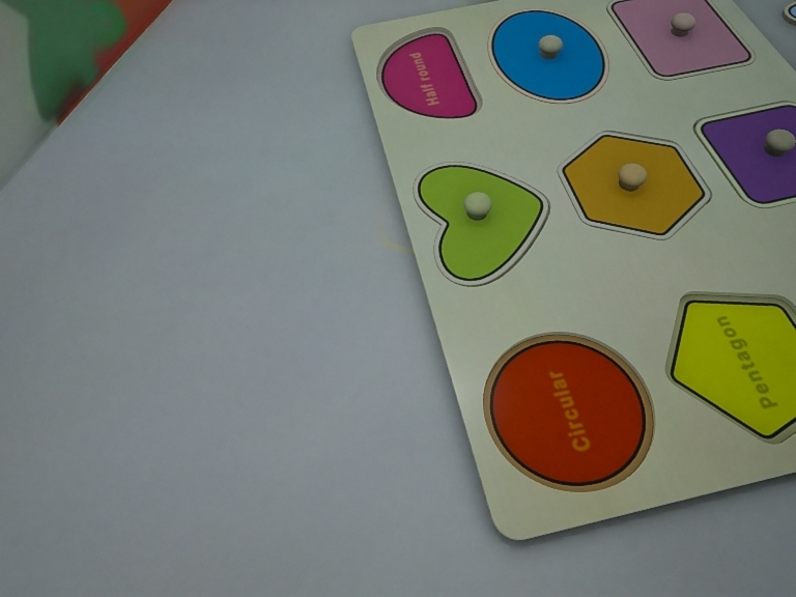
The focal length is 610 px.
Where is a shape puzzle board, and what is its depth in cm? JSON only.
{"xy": [631, 349], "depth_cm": 25.3}
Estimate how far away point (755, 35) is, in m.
0.353
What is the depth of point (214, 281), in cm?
28.9
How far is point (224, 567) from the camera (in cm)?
22.2
